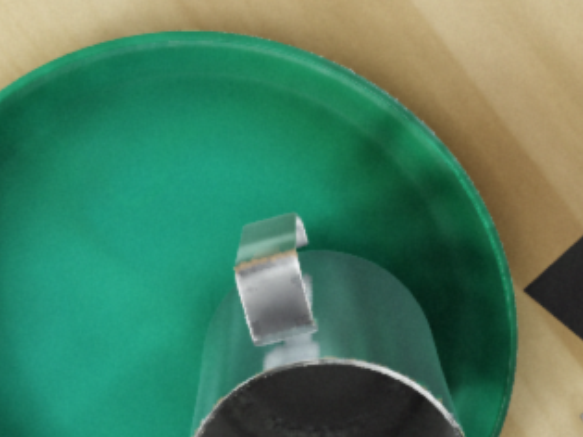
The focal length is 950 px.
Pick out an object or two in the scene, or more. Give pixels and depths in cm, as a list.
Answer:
- silver metal pitcher (284, 430): 30.2 cm

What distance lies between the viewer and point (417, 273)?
29.1 centimetres

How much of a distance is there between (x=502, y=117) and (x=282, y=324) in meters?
0.11

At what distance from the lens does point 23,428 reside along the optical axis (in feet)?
1.00

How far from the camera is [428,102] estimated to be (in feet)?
0.93

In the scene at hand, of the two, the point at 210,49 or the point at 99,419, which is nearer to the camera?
the point at 210,49

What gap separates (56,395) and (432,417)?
0.12 metres

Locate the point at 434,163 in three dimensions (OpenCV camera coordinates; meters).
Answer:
(0.041, -0.016, 0.274)

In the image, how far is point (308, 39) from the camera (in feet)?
0.91

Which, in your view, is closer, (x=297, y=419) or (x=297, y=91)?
(x=297, y=91)

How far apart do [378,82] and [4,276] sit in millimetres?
128

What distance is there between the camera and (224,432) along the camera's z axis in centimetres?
28.4

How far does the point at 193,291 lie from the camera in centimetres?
29.3

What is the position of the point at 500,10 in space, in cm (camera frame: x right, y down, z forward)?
(6.1, -6.0, 27.7)

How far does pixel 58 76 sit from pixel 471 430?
16.2cm

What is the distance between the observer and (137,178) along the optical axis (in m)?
0.28

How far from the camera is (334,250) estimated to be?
0.29m
